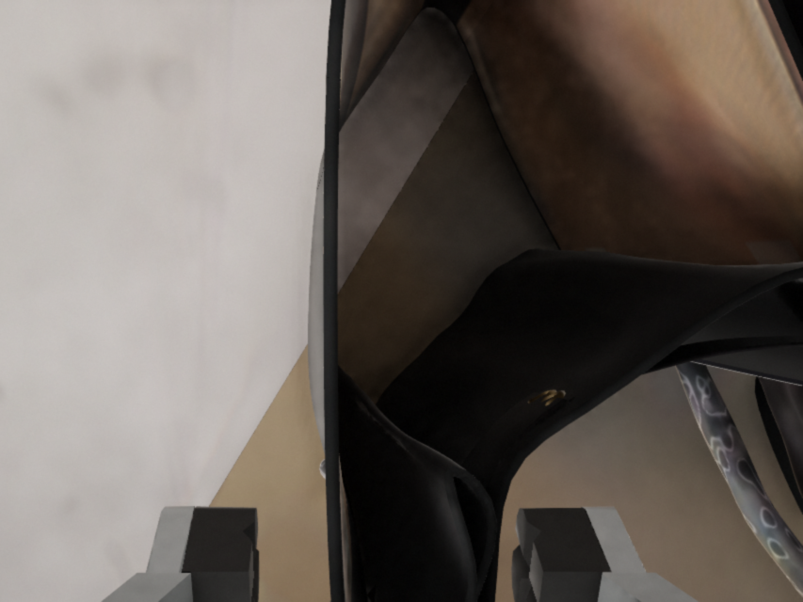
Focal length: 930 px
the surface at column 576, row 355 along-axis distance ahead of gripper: 113 mm
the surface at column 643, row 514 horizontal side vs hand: right
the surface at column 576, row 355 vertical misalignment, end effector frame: down by 28 mm
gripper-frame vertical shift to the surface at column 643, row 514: down by 175 mm
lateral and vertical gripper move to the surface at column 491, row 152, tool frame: right by 68 mm; down by 20 mm
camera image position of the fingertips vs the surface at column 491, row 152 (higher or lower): lower
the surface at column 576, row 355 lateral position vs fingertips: right by 62 mm
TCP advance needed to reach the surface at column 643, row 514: 231 mm
